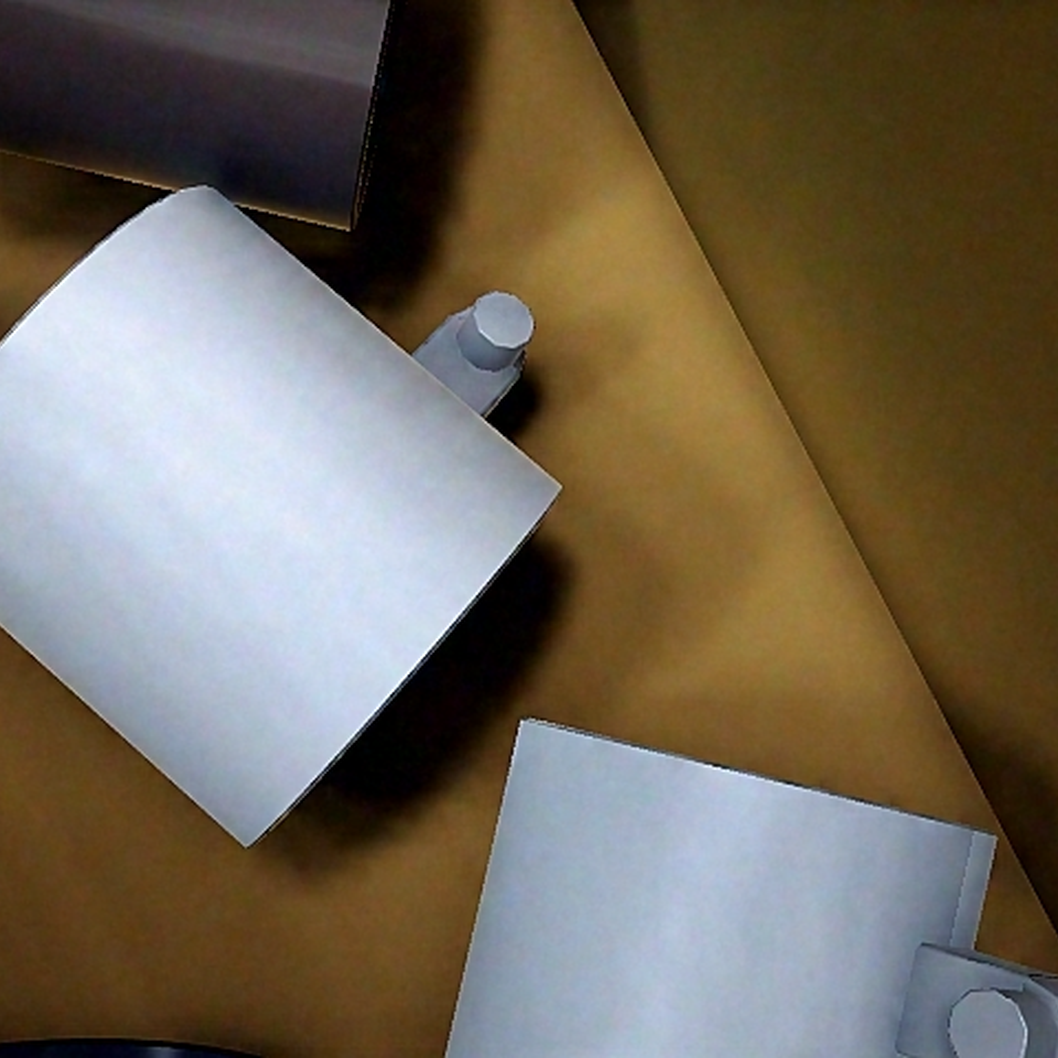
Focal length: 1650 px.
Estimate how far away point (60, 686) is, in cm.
22.3
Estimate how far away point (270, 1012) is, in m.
0.221
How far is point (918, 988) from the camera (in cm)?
17.3
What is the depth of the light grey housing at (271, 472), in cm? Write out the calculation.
Actual size: about 5.5 cm
Edges: (57, 280), (449, 633)
Size in the image = sqrt((449 - 57)^2 + (633 - 280)^2) = 528 px
Distance from the camera = focal length * actual size / size in the image = 1650 * 5.5 / 528 = 17.2 cm
